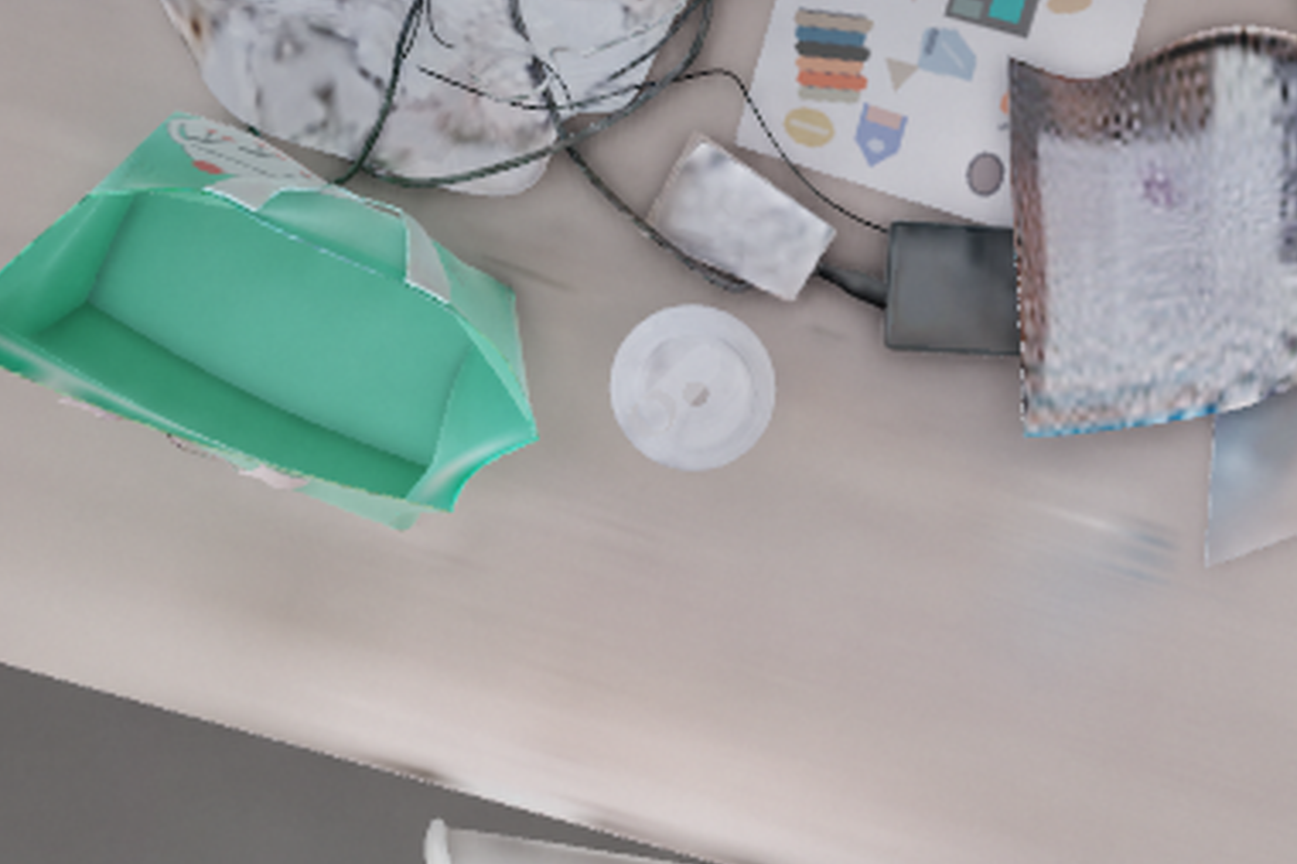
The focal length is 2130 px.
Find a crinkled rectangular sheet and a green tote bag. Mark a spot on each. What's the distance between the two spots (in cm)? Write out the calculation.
Crinkled rectangular sheet: at (1158, 329), depth ≈ 136.6 cm
Green tote bag: at (162, 268), depth ≈ 130.8 cm
Difference across the image ≈ 62.1 cm
Depth difference = 136.6 - 130.8 = 5.8 cm
Distance = √(difference across the image² + depth difference²) = √(62.1² + 5.8²) = 62.4 cm
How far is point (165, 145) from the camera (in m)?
1.159
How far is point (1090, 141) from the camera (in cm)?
135.8
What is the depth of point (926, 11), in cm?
134.4
